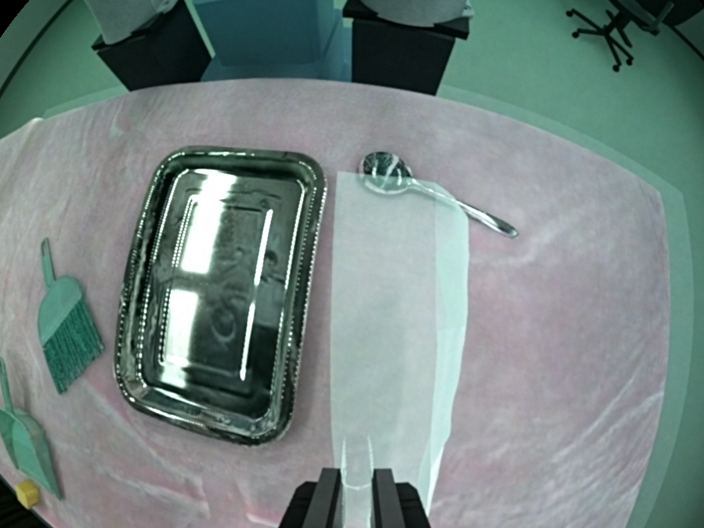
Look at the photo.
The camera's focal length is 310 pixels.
The TCP, moving up or down in the tool frame to center on the steel tray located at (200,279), needs to go 93 millimetres up.
The TCP, moving up or down in the tool frame to center on the green brush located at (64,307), needs to go 62 millimetres up.
Aligning the TCP with the steel tray requires a shift to the left.
Along where the gripper points, the separation between its tips and the green brush is 149 millimetres.
Relative to the end effector, the green brush falls on the left.
